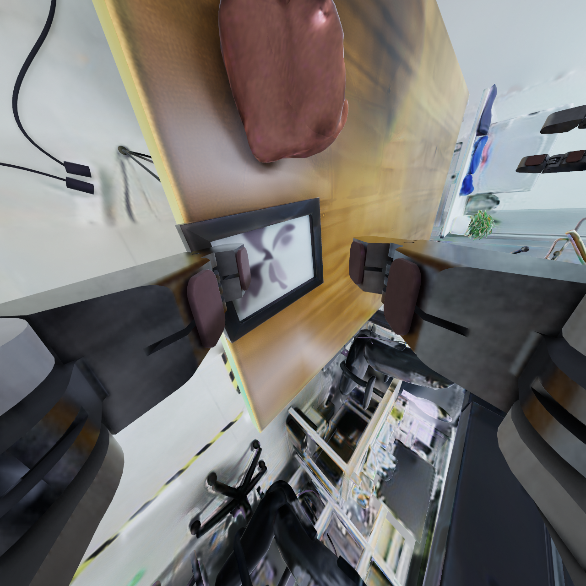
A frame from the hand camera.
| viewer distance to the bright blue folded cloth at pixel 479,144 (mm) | 842 |
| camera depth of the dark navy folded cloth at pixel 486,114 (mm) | 761 |
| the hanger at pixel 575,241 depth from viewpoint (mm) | 669 |
